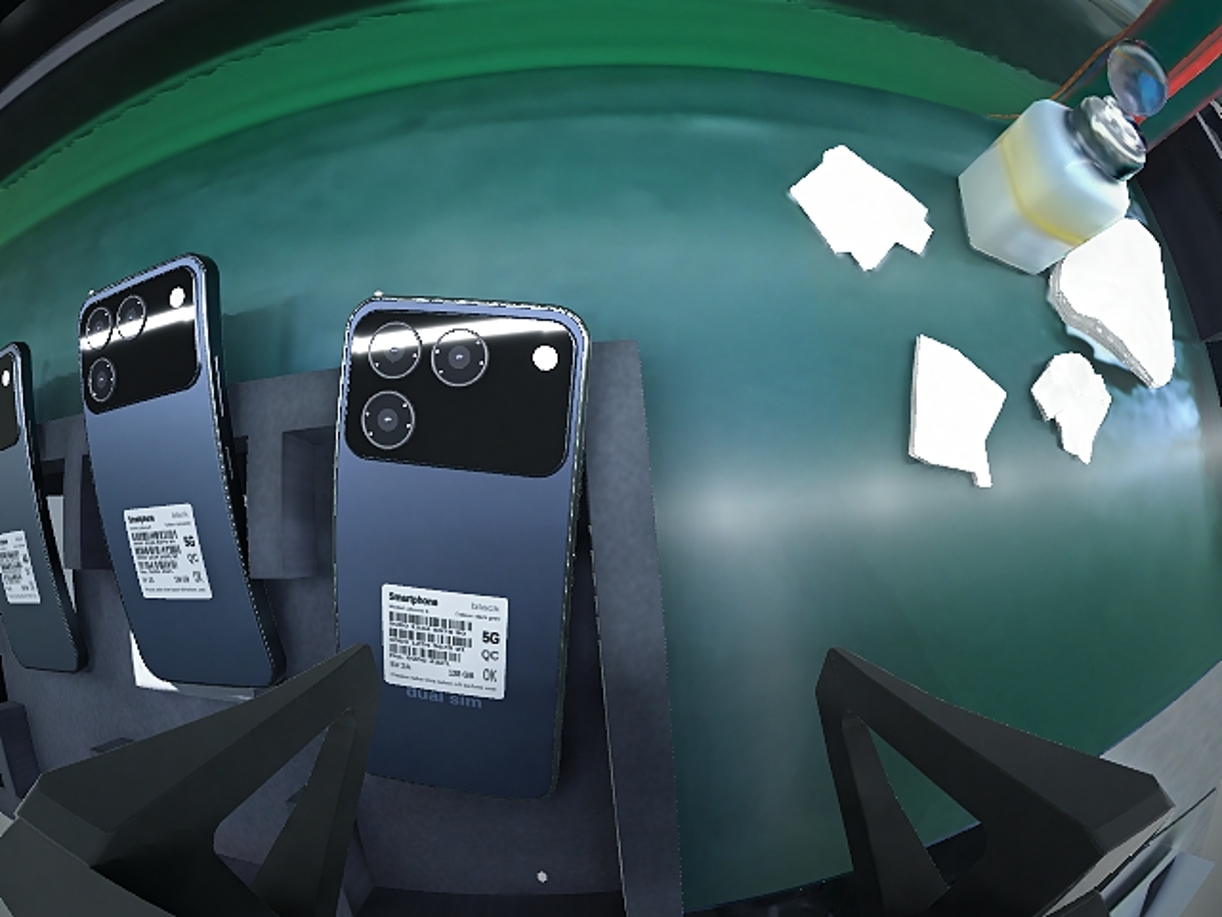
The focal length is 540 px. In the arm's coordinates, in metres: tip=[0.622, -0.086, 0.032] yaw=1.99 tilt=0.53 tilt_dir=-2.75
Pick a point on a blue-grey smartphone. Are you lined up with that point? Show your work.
Blue-grey smartphone: at (155, 375)
Spot straight below the gripper: (594, 627)
Error right in the picture: about -0.159 m
Error up in the picture: about 0.078 m
Picture right, in the arm's axes = (cos(yaw), sin(yaw)) = (cos(1.99), sin(1.99)) = (-0.407, 0.913)
Picture up, in the arm's axes = (-sin(yaw), cos(yaw)) = (-0.913, -0.407)
Move = error right * picture right + error up * picture up = -0.159 * (-0.407, 0.913) + 0.078 * (-0.913, -0.407) = (-0.007, -0.177) m
Target = tip + move = (0.622, -0.086) + (-0.007, -0.177) = (0.615, -0.263) m
Distance to move = sqrt((-0.007)^2 + (-0.177)^2) = 0.177 m
Lined up (within 0.02 m)? 0.177 >= 0.02, so no
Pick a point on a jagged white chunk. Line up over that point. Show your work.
Jagged white chunk: at (1072, 398)
Spot straight below the gripper: (594, 627)
Error right in the picture: about 0.238 m
Error up in the picture: about 0.094 m
Picture right, in the arm's axes = (cos(yaw), sin(yaw)) = (cos(1.99), sin(1.99)) = (-0.407, 0.913)
Picture up, in the arm's axes = (-sin(yaw), cos(yaw)) = (-0.913, -0.407)
Move = error right * picture right + error up * picture up = 0.238 * (-0.407, 0.913) + 0.094 * (-0.913, -0.407) = (-0.183, 0.179) m
Target = tip + move = (0.622, -0.086) + (-0.183, 0.179) = (0.439, 0.093) m
Distance to move = sqrt((-0.183)^2 + 0.179^2) = 0.256 m
Lined up before moving (within 0.02 m)? 0.256 >= 0.02, so no
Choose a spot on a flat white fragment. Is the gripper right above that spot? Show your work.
Flat white fragment: at (957, 417)
Spot straight below the gripper: (594, 627)
Error right in the picture: about 0.151 m
Error up in the picture: about 0.079 m
Picture right, in the arm's axes = (cos(yaw), sin(yaw)) = (cos(1.99), sin(1.99)) = (-0.407, 0.913)
Picture up, in the arm's axes = (-sin(yaw), cos(yaw)) = (-0.913, -0.407)
Move = error right * picture right + error up * picture up = 0.151 * (-0.407, 0.913) + 0.079 * (-0.913, -0.407) = (-0.134, 0.106) m
Target = tip + move = (0.622, -0.086) + (-0.134, 0.106) = (0.488, 0.020) m
Distance to move = sqrt((-0.134)^2 + 0.106^2) = 0.171 m
Lined up (within 0.02 m)? 0.171 >= 0.02, so no
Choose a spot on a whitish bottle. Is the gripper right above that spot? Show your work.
Whitish bottle: at (1095, 148)
Spot straight below the gripper: (594, 627)
Error right in the picture: about 0.199 m
Error up in the picture: about 0.179 m
Picture right, in the arm's axes = (cos(yaw), sin(yaw)) = (cos(1.99), sin(1.99)) = (-0.407, 0.913)
Picture up, in the arm's axes = (-sin(yaw), cos(yaw)) = (-0.913, -0.407)
Move = error right * picture right + error up * picture up = 0.199 * (-0.407, 0.913) + 0.179 * (-0.913, -0.407) = (-0.244, 0.109) m
Target = tip + move = (0.622, -0.086) + (-0.244, 0.109) = (0.378, 0.023) m
Distance to move = sqrt((-0.244)^2 + 0.109^2) = 0.267 m
Lined up (within 0.02 m)? 0.267 >= 0.02, so no
